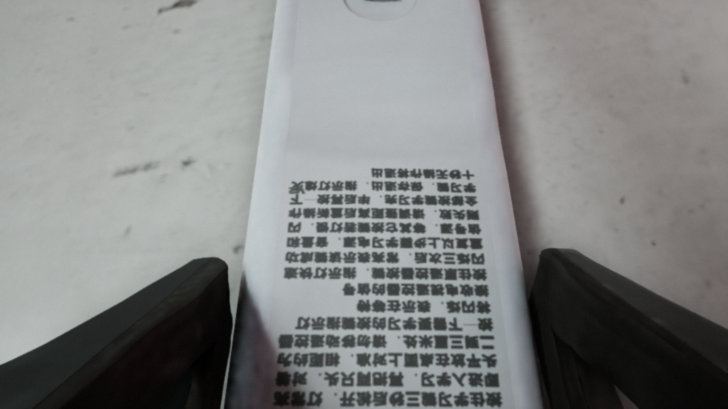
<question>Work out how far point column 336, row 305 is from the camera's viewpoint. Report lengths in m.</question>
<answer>0.075 m</answer>
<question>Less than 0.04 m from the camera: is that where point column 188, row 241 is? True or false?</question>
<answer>false</answer>
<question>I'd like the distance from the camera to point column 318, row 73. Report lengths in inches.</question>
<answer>3.8 in</answer>
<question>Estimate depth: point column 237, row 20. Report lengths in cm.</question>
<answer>13.9 cm</answer>
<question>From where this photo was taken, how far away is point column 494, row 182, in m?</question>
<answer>0.087 m</answer>
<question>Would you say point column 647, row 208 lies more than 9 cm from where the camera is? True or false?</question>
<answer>true</answer>
